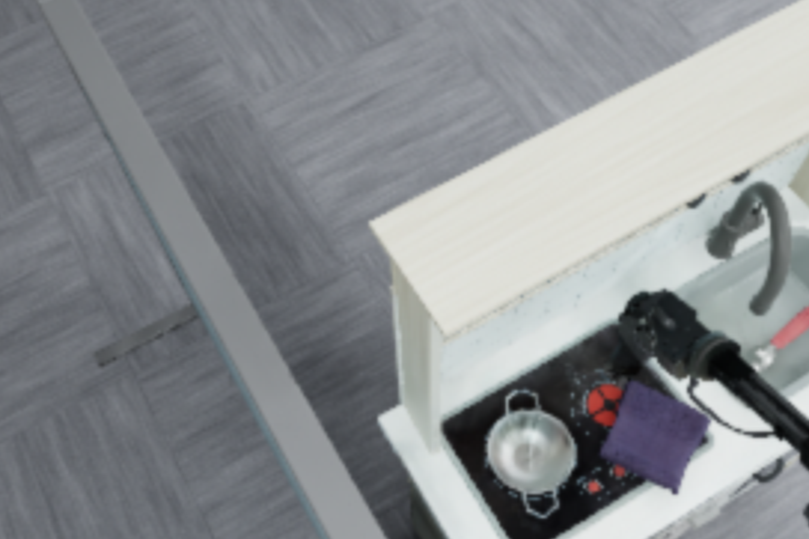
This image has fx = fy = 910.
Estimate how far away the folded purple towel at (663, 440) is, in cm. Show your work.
Actual span ~ 9.4 cm
Opposite edges: (616, 417), (692, 454)
Apparent span = sqrt((692 - 616)**2 + (454 - 417)**2) = 85 px
Distance from the camera = focal length * actual span / apparent span = 910 * 9.4 / 85 = 100.6 cm
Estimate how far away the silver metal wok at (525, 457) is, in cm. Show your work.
Actual span ~ 9.4 cm
Opposite edges: (502, 479), (561, 424)
Apparent span = sqrt((561 - 502)**2 + (479 - 424)**2) = 81 px
Distance from the camera = focal length * actual span / apparent span = 910 * 9.4 / 81 = 105.6 cm
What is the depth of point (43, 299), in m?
1.908
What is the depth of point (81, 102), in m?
2.149
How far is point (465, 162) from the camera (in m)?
2.041
